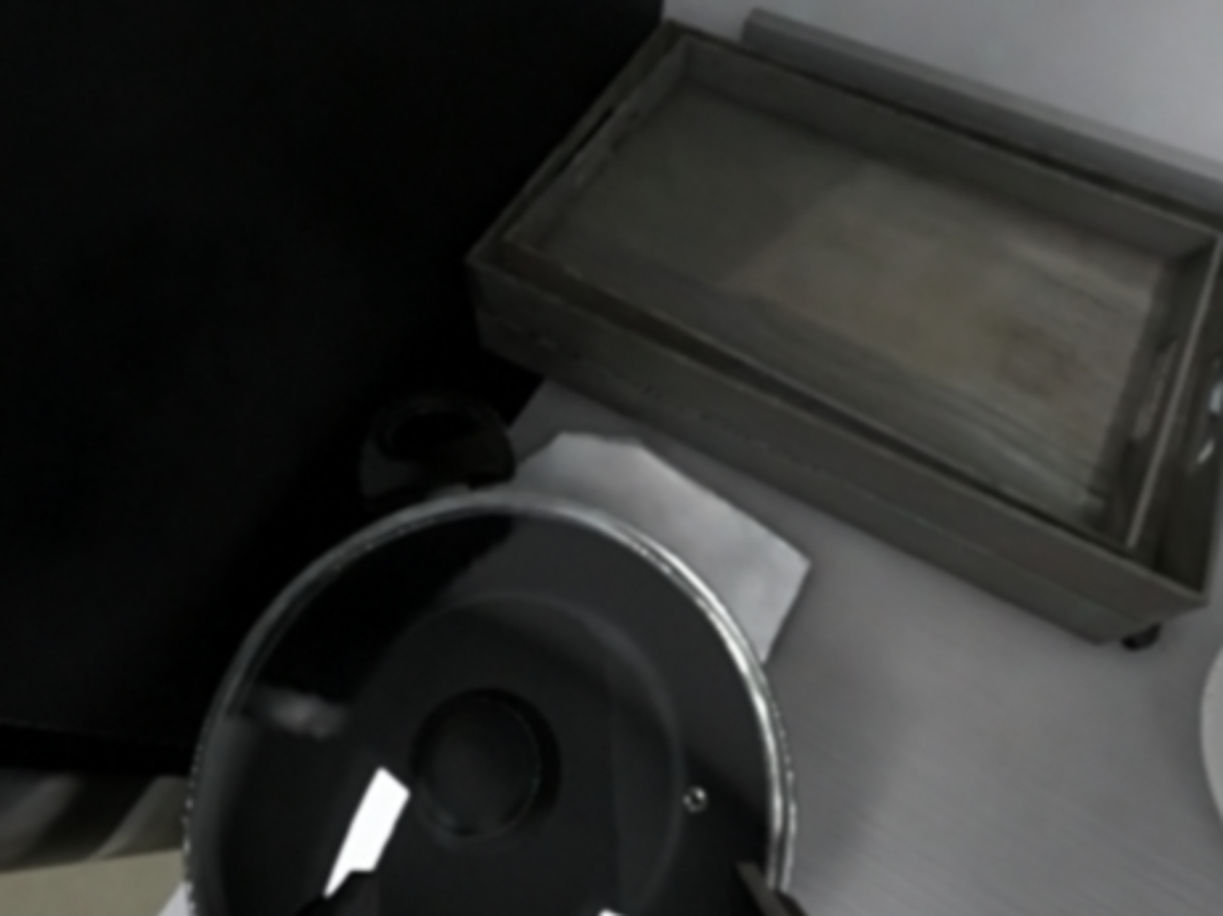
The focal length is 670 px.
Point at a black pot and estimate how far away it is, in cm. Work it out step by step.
Pixel: (390, 472)
Edge pixels: (354, 461), (505, 428)
Span in pixels = sqrt((505 - 354)^2 + (461 - 428)^2) = 155 px
Physical span ≈ 8.0 cm
Depth = focal length * physical span / span in pixels = 670 * 8.0 / 155 = 34.6 cm
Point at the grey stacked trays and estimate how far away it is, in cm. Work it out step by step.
Pixel: (641, 411)
Edge pixels: (476, 327), (1123, 637)
Span in pixels = sqrt((1123 - 476)^2 + (637 - 327)^2) = 717 px
Physical span ≈ 45.5 cm
Depth = focal length * physical span / span in pixels = 670 * 45.5 / 717 = 42.5 cm
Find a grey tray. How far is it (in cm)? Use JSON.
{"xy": [1184, 541], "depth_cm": 37.1}
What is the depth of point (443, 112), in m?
0.364
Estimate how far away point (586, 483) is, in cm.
45.0
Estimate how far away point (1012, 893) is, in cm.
35.9
